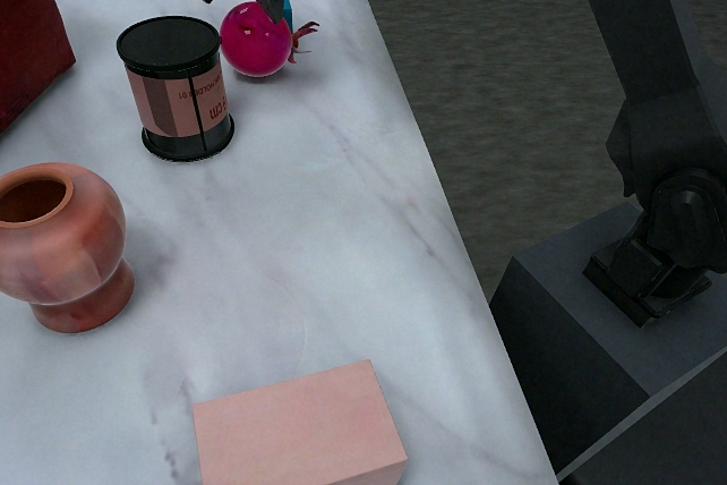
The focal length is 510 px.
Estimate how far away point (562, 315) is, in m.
0.403
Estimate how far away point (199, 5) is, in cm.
69.8
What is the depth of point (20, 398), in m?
0.338
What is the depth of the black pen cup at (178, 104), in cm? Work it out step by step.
Real span ≈ 13.3 cm
Opposite edges: (163, 15), (188, 161)
Apparent span = sqrt((188 - 163)^2 + (161 - 15)^2) = 148 px
Depth = focal length * real span / apparent span = 510 * 13.3 / 148 = 45.8 cm
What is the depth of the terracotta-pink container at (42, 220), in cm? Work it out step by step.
Real span ≈ 8.9 cm
Opposite edges: (14, 297), (104, 180)
Apparent span = sqrt((104 - 14)^2 + (297 - 180)^2) = 148 px
Depth = focal length * real span / apparent span = 510 * 8.9 / 148 = 30.7 cm
